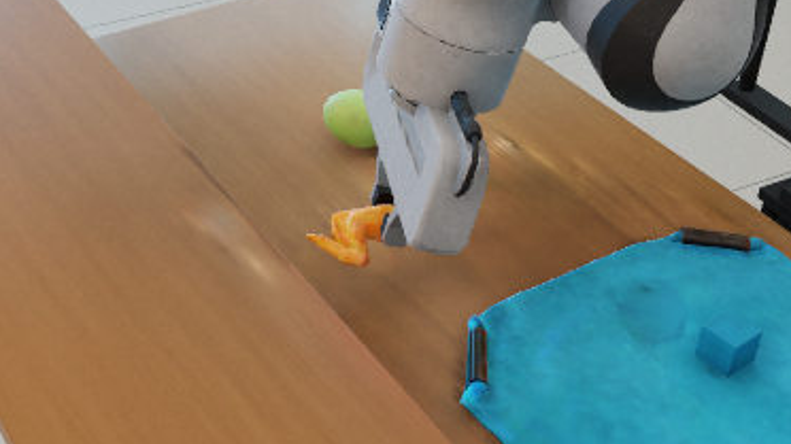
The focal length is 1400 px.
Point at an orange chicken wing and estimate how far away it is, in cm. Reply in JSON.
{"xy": [349, 226], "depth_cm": 99.0}
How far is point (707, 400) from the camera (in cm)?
92.6
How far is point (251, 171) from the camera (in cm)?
113.9
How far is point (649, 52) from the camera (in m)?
0.802
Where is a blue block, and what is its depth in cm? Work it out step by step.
Position in the image: (724, 340)
Opposite edges: (712, 366), (744, 318)
Apparent span = √((744 − 712)² + (366 − 318)²) = 58 px
Physical span ≈ 3.9 cm
Distance = focal length × physical span / apparent span = 1400 × 3.9 / 58 = 94.1 cm
